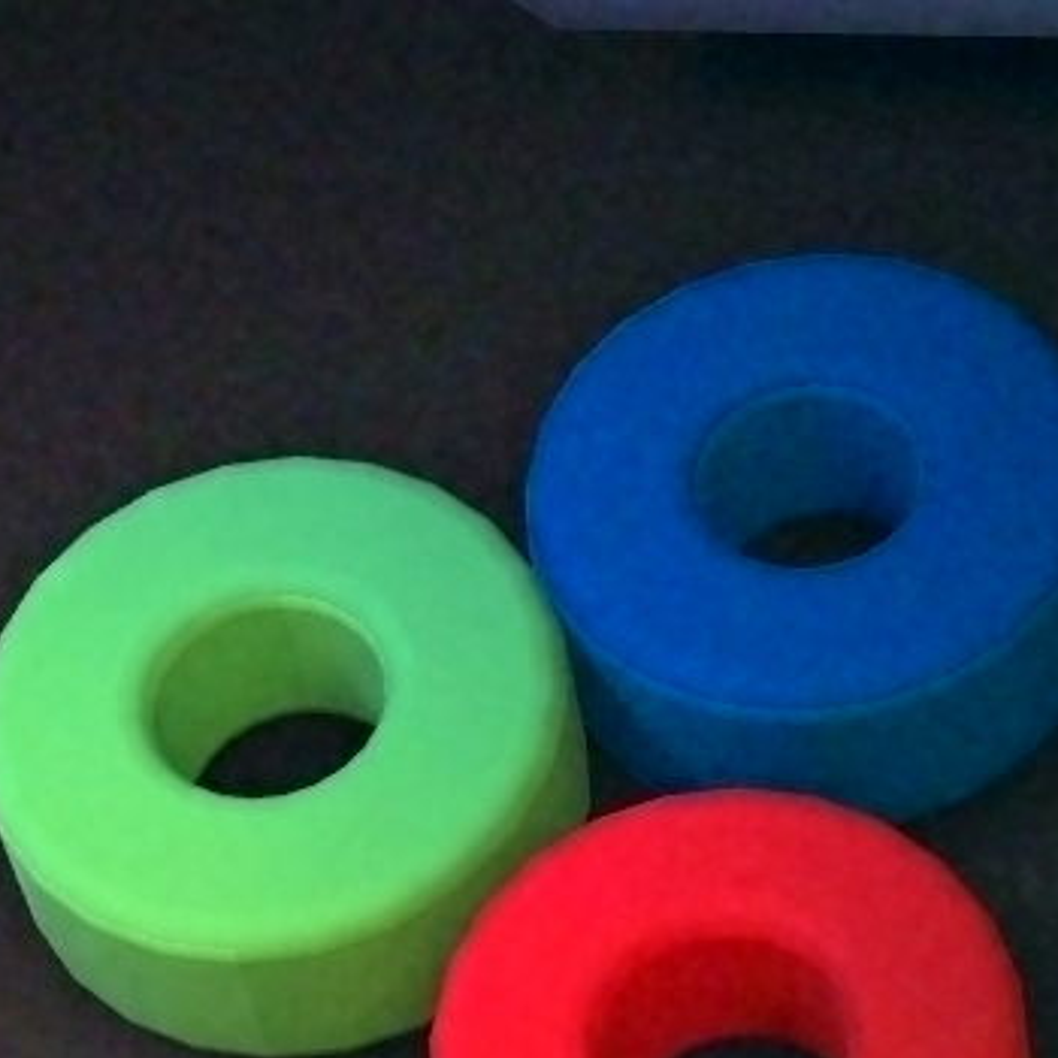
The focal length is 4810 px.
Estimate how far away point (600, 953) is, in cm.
28.6
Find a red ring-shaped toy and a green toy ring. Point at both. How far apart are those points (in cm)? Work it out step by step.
Red ring-shaped toy: at (678, 884), depth ≈ 28.7 cm
Green toy ring: at (285, 887), depth ≈ 29.4 cm
Gap across the image ≈ 2.3 cm
Depth gap = 29.4 − 28.7 = 0.7 cm
Total distance = √(gap across the image² + depth gap²) = √(2.3² + 0.7²) = 2.4 cm
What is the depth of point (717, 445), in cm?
30.7
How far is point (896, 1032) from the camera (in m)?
0.279
